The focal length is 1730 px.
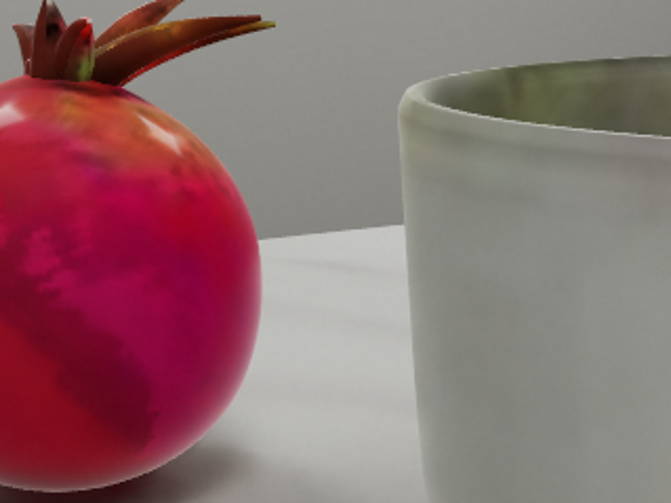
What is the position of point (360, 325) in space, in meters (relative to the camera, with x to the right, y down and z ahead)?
(0.006, 0.019, 0.443)

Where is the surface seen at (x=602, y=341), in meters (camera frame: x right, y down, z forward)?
(0.020, 0.007, 0.129)

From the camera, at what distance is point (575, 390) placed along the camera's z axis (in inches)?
5.18

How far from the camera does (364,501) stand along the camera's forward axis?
1.005 ft

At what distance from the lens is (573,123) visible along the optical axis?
0.638ft

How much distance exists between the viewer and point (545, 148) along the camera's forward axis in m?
0.13

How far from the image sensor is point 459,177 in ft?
0.46

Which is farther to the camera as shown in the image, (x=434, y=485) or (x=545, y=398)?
(x=434, y=485)

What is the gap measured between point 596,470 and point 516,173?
0.02 meters

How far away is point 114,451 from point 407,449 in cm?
6.8

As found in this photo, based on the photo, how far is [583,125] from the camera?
0.641ft

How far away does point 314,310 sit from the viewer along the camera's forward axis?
0.46 m

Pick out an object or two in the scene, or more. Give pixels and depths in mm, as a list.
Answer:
- red pomegranate (19,289): 278 mm

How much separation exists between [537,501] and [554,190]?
0.03 metres

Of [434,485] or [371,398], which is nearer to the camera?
[434,485]

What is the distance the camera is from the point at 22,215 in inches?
11.00

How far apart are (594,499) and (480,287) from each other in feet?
0.06
